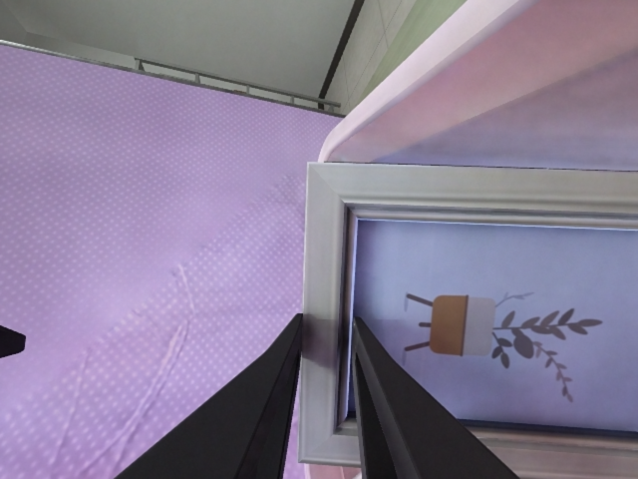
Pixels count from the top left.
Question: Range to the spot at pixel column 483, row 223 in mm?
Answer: 98 millimetres

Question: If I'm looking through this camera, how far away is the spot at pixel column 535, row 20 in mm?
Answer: 53 millimetres

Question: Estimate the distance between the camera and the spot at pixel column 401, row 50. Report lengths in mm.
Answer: 351 millimetres

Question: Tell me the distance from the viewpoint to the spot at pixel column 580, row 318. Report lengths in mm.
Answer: 102 millimetres

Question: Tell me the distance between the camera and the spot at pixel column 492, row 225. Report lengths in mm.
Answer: 100 millimetres

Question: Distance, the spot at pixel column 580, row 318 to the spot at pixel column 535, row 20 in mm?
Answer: 123 millimetres

